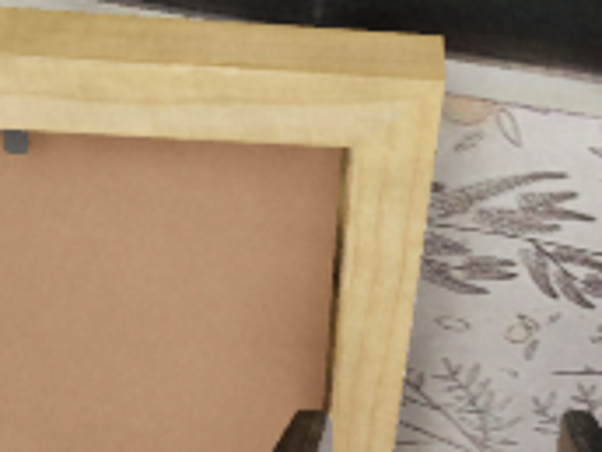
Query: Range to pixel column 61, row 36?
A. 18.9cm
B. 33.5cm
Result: A. 18.9cm
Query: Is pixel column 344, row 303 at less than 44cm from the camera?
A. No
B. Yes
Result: B. Yes
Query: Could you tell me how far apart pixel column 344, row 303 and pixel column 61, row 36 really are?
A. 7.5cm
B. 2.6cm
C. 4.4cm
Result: A. 7.5cm
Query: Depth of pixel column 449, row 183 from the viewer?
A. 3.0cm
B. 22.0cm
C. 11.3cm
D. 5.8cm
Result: B. 22.0cm
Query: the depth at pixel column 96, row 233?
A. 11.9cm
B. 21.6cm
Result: B. 21.6cm
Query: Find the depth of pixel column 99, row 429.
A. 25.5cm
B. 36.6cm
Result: A. 25.5cm
